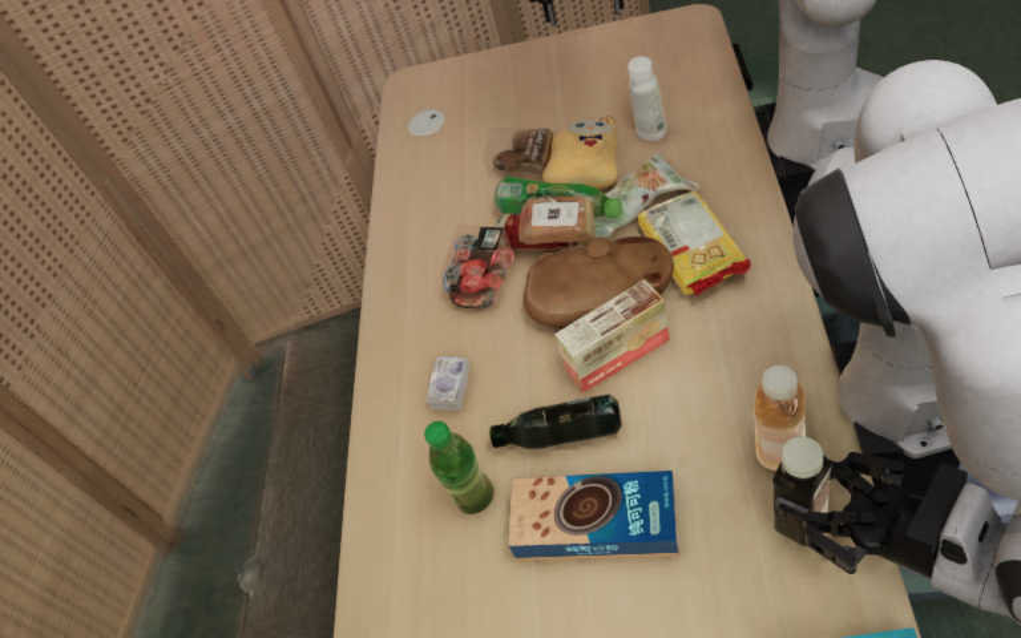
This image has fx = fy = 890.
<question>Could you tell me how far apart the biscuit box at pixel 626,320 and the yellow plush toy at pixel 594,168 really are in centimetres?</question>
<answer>35 cm</answer>
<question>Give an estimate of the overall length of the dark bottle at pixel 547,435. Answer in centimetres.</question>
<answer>16 cm</answer>
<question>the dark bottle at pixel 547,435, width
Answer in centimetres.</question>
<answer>5 cm</answer>
